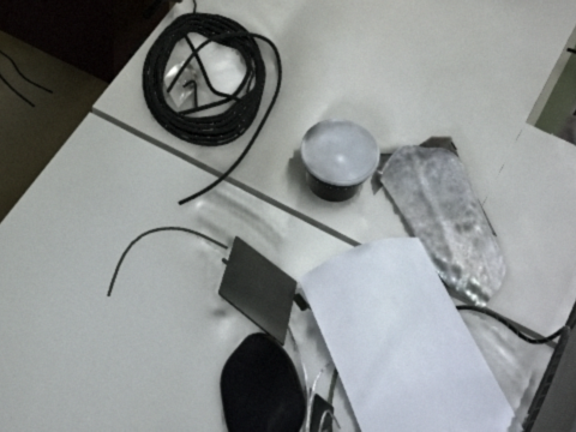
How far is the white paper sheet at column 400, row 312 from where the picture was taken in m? About 1.62 m.
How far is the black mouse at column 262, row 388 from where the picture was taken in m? About 1.53 m.
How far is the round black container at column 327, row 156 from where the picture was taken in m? About 1.68 m.
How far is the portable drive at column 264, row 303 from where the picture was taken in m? About 1.63 m.
